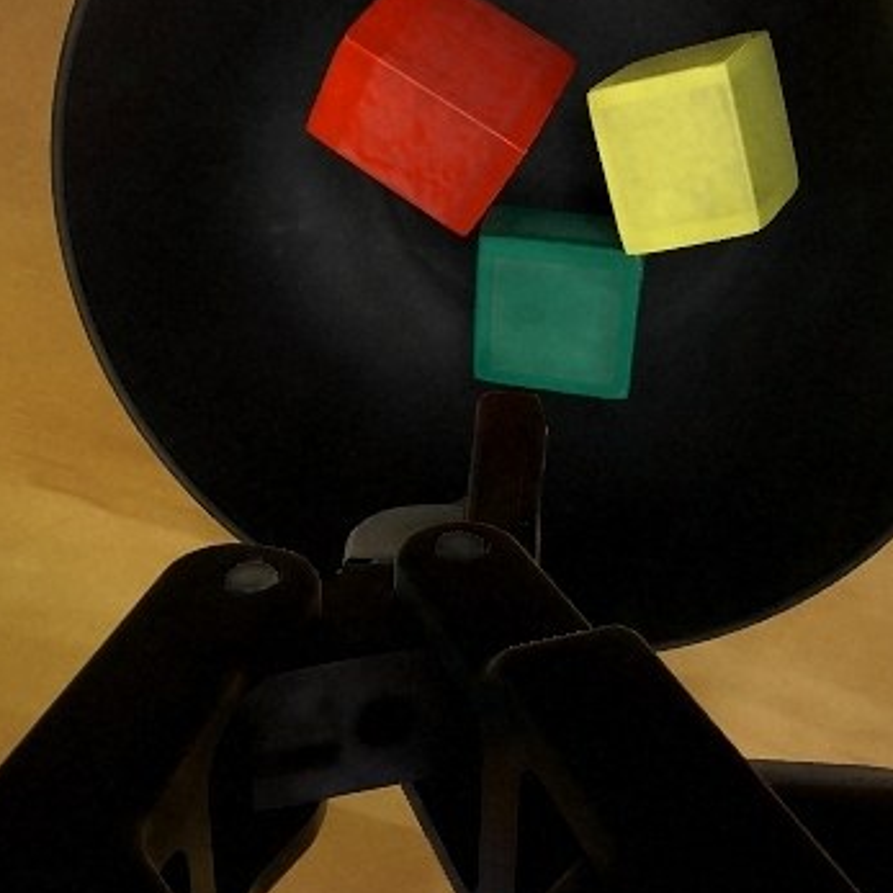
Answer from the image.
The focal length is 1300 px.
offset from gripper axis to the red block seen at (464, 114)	4.1 centimeters to the left / 2.7 centimeters up.
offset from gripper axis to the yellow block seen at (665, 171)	0.2 centimeters to the left / 1.6 centimeters up.
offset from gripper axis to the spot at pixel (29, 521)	16.3 centimeters to the left / 9.6 centimeters down.
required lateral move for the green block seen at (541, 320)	Left.
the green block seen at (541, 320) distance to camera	26.9 centimeters.
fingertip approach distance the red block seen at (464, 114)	8.7 centimeters.
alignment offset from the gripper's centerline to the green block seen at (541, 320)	2.6 centimeters to the left / 1.8 centimeters down.
